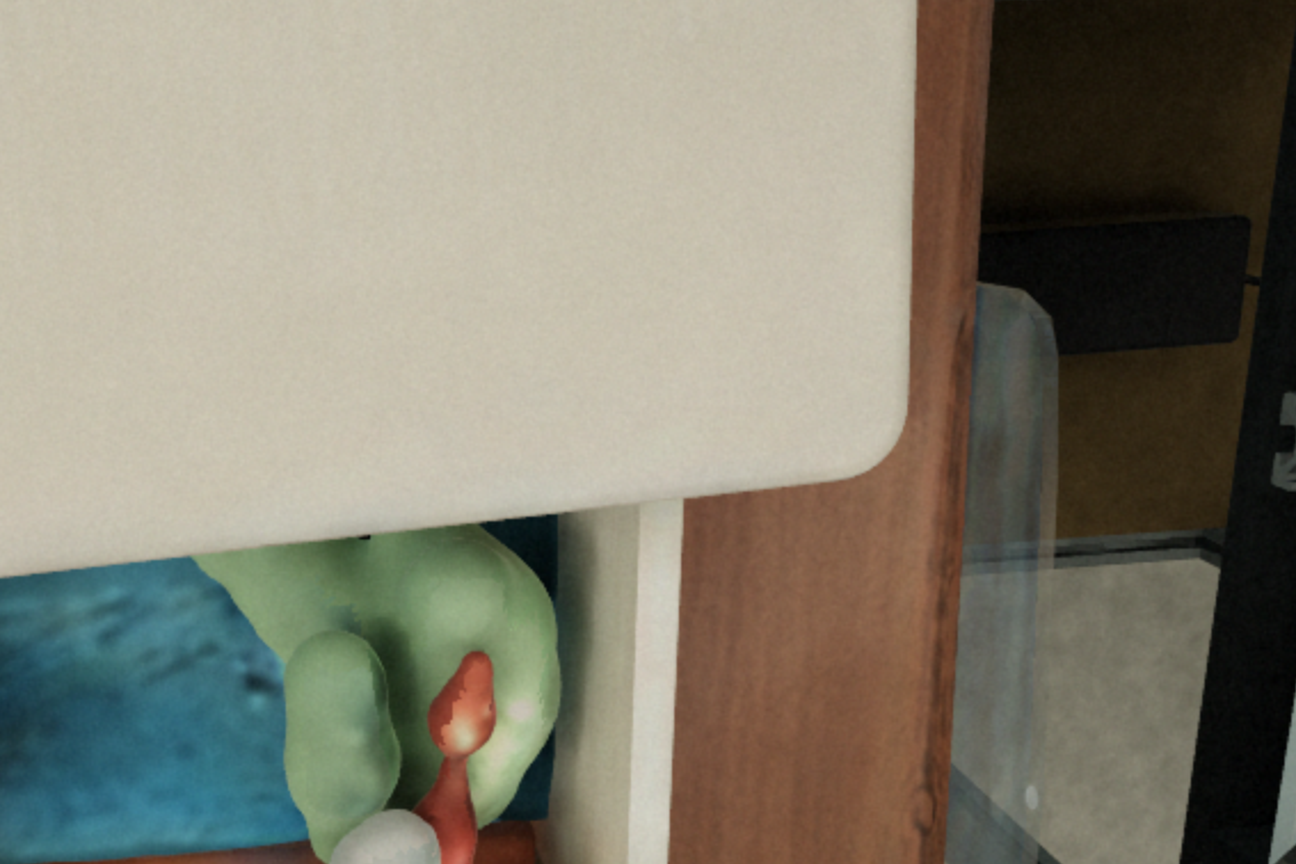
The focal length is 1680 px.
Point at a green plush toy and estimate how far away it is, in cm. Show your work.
Location: (371, 627)
Opposite edges: (286, 744), (557, 630)
Size in pixels = √((557 − 286)² + (744 − 630)²) = 294 px
True size ≈ 3.8 cm
Distance from the camera = focal length × true size / size in pixels = 1680 × 3.8 / 294 = 21.7 cm
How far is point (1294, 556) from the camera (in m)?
0.352
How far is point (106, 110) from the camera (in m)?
0.161
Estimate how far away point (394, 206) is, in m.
0.168
